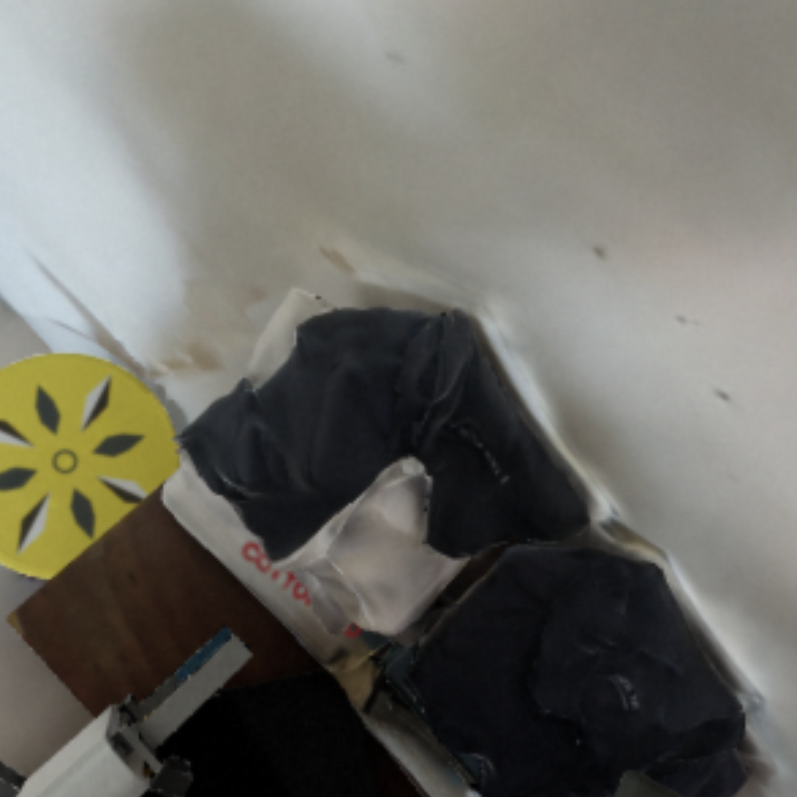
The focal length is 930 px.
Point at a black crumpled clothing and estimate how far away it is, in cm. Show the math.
Location: (529, 654)
Endpoints: (478, 763), (694, 636)
Apparent size = √((694 − 478)² + (763 − 636)²) = 251 px
Actual size ≈ 19.8 cm
Depth = focal length × actual size / apparent size = 930 × 19.8 / 251 = 73.4 cm
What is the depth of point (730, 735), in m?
0.714
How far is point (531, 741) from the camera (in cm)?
71.3
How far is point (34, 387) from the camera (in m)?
1.410
